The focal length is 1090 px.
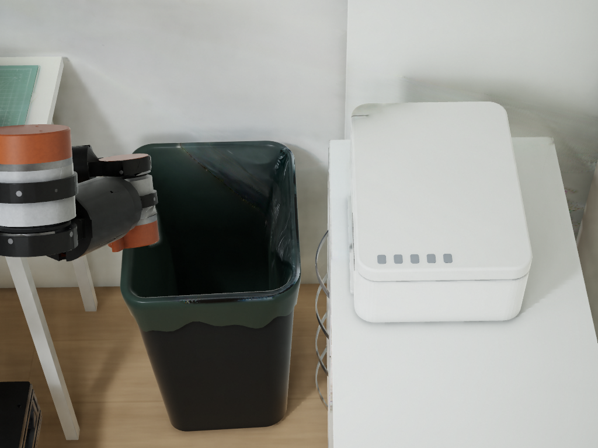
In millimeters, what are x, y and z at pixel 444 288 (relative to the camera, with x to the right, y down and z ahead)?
(249, 111, 1866)

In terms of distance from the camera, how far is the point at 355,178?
1.973 meters

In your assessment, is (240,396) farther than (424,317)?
Yes

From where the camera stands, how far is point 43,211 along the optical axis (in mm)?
1506

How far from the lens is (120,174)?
179.3cm

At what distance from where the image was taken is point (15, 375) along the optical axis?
2757mm

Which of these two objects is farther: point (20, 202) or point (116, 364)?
point (116, 364)

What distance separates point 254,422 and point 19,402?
0.599 metres

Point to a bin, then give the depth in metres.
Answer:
[244, 245], 2.627 metres

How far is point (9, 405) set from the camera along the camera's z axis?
7.422 ft

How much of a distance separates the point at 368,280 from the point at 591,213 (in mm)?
784

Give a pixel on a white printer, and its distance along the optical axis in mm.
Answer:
(444, 167), 1991 mm

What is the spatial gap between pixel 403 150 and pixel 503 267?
32.0cm

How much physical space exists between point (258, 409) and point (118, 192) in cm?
99.3

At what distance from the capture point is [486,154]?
2.012m

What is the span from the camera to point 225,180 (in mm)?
2515

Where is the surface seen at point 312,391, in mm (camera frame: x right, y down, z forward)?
(34, 417, 2715)

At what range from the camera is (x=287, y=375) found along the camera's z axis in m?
2.509

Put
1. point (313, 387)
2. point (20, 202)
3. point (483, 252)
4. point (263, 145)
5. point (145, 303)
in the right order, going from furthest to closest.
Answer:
point (313, 387), point (263, 145), point (145, 303), point (483, 252), point (20, 202)
